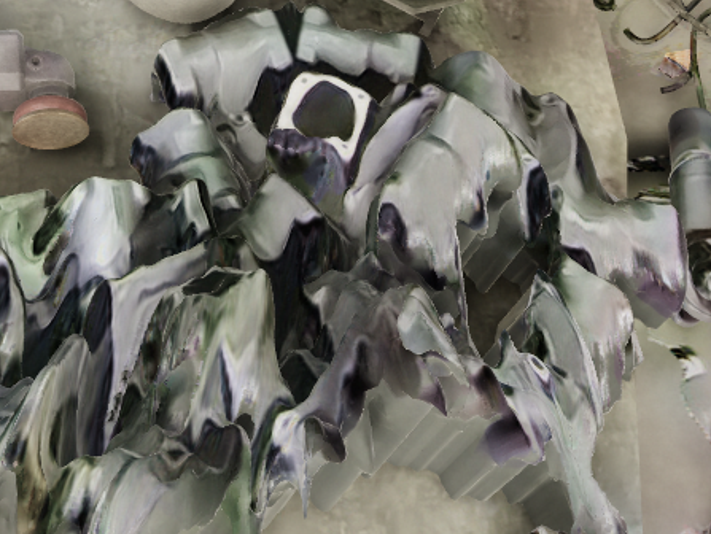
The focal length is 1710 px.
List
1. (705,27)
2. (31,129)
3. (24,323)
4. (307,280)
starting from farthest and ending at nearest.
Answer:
(705,27) > (31,129) > (307,280) > (24,323)

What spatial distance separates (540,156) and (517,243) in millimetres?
114

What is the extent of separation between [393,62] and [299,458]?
0.500 meters

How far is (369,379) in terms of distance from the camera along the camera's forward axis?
1.426 m

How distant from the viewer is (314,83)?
1632 mm

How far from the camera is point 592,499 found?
1583mm

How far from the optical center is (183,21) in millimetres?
1778

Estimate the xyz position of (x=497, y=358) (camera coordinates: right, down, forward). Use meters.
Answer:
(0.130, 0.084, 1.583)

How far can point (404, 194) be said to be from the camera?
1.499m

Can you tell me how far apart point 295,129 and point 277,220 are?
11.3 centimetres

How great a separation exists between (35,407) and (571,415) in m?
0.516

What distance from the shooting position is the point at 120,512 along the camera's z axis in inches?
52.93

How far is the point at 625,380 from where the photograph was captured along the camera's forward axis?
5.636 ft

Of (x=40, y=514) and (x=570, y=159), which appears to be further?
(x=570, y=159)

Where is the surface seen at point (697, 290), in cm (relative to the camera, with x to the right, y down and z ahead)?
(37.0, 2.5, 187.0)

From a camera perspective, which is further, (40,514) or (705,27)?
(705,27)

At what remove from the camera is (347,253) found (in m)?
1.573

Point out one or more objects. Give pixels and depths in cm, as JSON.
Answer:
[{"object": "shiny metal casting", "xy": [148, 491], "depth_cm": 133.9}]
